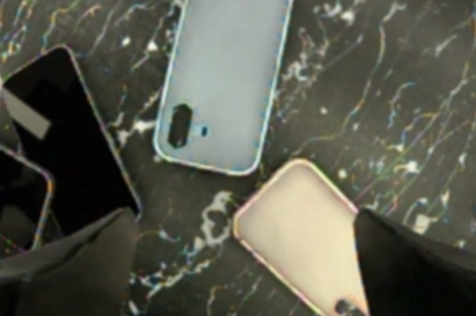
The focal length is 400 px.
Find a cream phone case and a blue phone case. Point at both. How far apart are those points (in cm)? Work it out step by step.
Cream phone case: at (295, 232), depth ≈ 28.2 cm
Blue phone case: at (253, 33), depth ≈ 28.4 cm
Offset in the image plane ≈ 14.8 cm
Depth offset = 28.4 - 28.2 = 0.2 cm
Straight-line distance = √(offset in the image plane² + depth offset²) = √(14.8² + 0.2²) = 14.8 cm
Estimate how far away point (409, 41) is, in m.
0.285
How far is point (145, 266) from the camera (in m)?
0.288
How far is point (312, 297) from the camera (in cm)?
28.0
